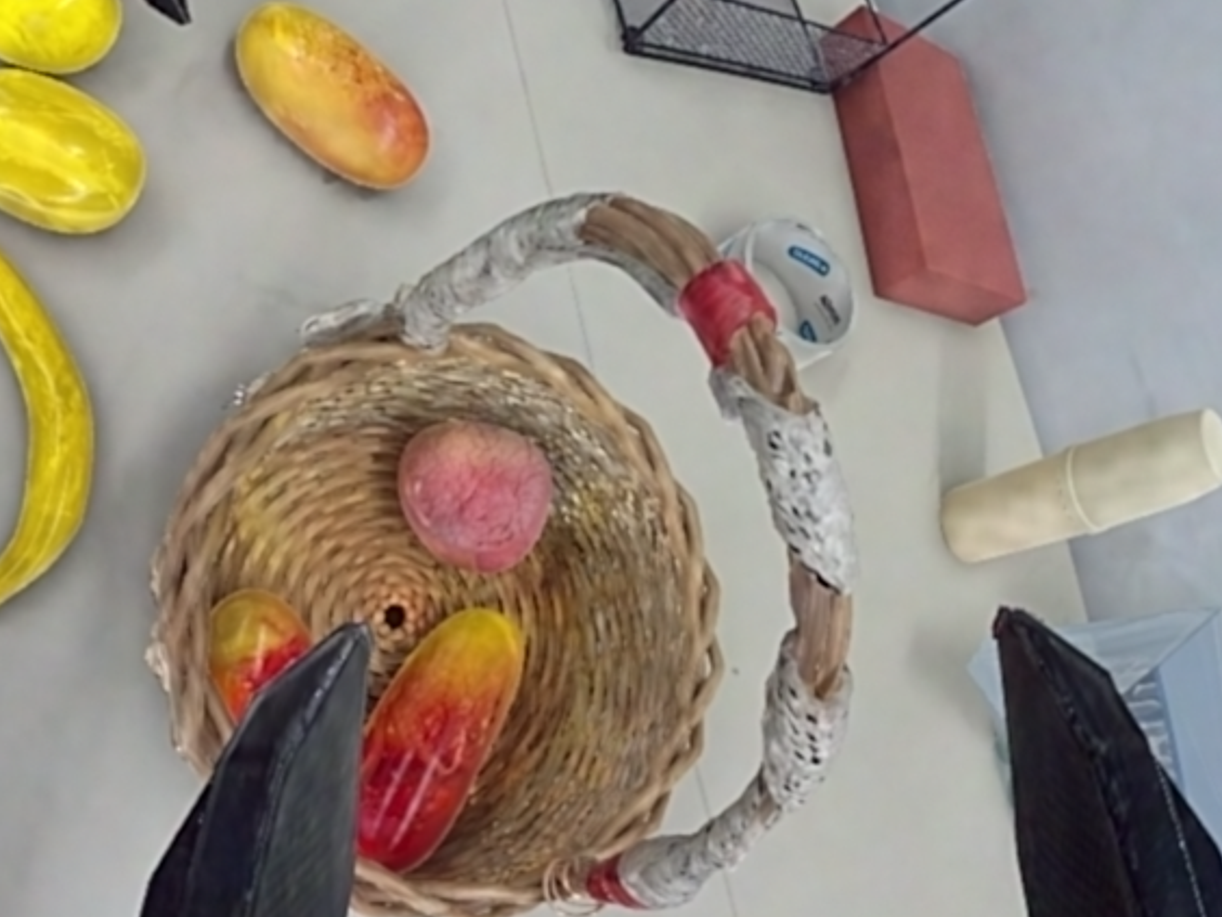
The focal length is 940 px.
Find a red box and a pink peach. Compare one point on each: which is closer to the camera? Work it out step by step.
Red box: pixel (921, 202), depth ≈ 61.1 cm
Pink peach: pixel (497, 488), depth ≈ 34.3 cm
Comparison: 34.3 < 61.1
Answer: pink peach
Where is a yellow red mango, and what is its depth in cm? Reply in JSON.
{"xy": [276, 48], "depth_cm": 38.1}
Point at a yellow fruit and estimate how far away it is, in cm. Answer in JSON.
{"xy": [18, 146], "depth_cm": 29.8}
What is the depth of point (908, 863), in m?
0.494
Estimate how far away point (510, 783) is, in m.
0.370
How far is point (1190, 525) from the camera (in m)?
0.624
